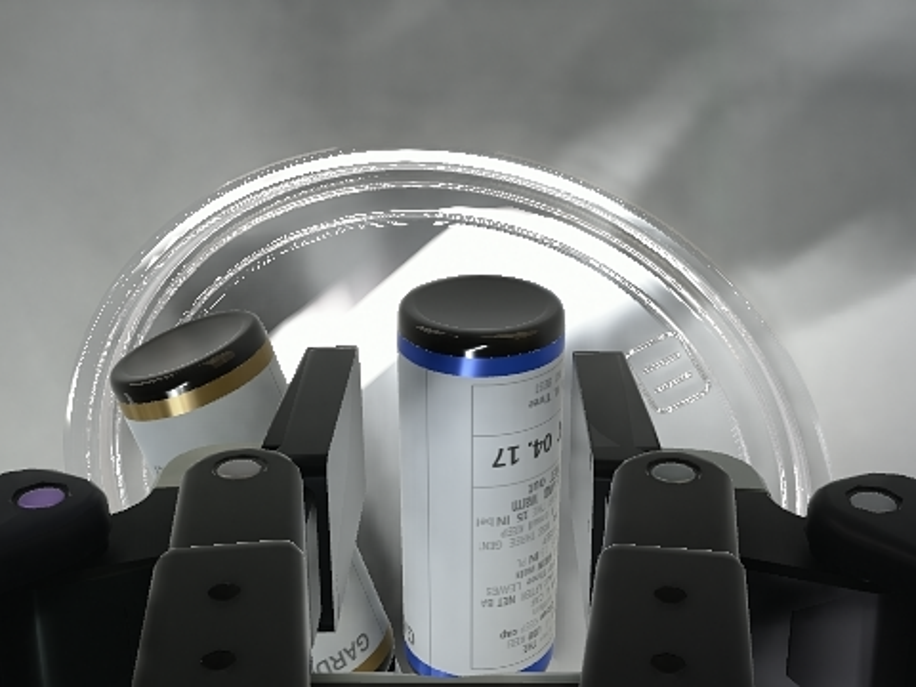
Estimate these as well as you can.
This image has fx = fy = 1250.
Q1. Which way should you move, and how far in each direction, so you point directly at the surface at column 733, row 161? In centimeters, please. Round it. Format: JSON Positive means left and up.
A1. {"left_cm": -4, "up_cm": 3}

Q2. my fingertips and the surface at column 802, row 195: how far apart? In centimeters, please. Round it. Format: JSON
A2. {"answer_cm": 6}

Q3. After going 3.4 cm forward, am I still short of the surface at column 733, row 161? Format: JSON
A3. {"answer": false}

